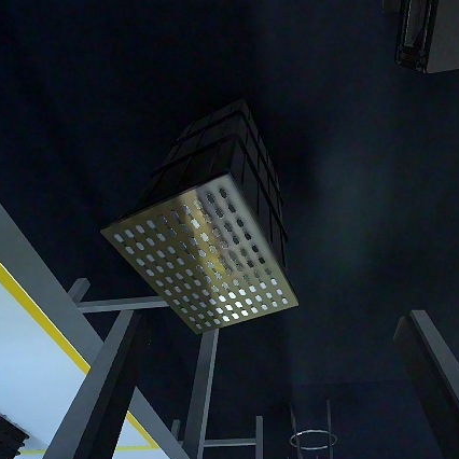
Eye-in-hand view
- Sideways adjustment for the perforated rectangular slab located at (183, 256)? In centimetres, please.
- left: 12.4 cm
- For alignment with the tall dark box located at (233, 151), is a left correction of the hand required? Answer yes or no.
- yes
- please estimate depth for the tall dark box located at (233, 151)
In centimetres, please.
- 49.0 cm
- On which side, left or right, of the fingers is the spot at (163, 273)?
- left
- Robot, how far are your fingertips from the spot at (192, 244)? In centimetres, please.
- 38.8 cm
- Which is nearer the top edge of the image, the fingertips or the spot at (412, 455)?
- the fingertips
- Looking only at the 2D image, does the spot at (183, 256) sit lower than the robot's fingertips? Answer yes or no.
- no
